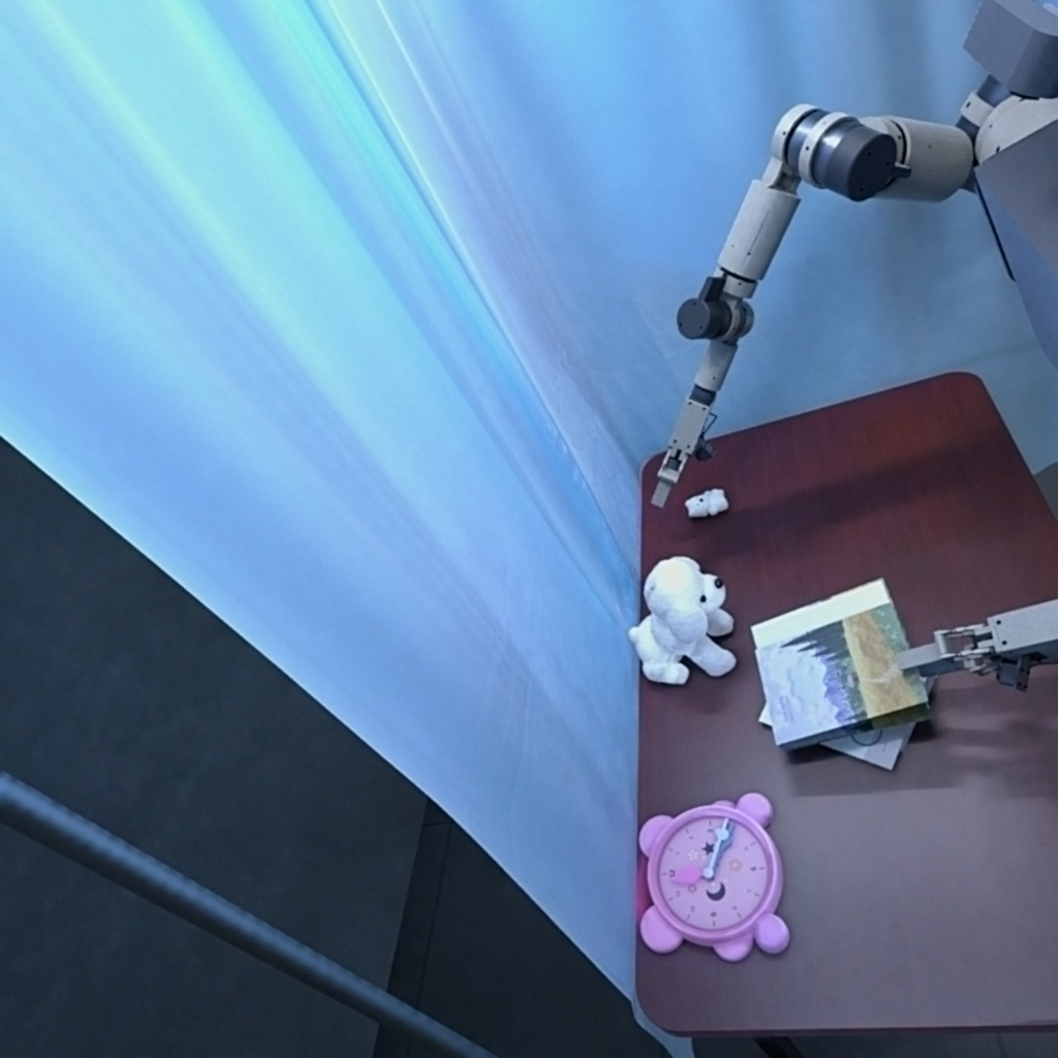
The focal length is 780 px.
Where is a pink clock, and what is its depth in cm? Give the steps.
Position in the image: (703, 856)
Opposite edges: (702, 806), (716, 952)
Size in the image = √((716 − 702)² + (952 − 806)²) = 147 px
Actual size ≈ 17.4 cm
Distance from the camera = focal length × actual size ÷ size in the image = 780 × 17.4 ÷ 147 = 92.3 cm
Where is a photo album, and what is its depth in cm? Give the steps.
Position in the image: (843, 641)
Opposite edges: (762, 681), (906, 638)
Size in the image = √((906 − 762)² + (681 − 638)²) = 150 px
Actual size ≈ 18.8 cm
Distance from the camera = focal length × actual size ÷ size in the image = 780 × 18.8 ÷ 150 = 97.8 cm
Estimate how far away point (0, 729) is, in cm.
123.5
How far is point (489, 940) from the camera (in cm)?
185.8
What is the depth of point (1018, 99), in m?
0.984
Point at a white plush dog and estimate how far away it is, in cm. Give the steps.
Position in the image: (664, 644)
Opposite edges: (629, 631), (722, 610)
Size in the image = √((722 − 629)² + (631 − 610)²) = 95 px
Actual size ≈ 14.9 cm
Distance from the camera = focal length × actual size ÷ size in the image = 780 × 14.9 ÷ 95 = 122.3 cm
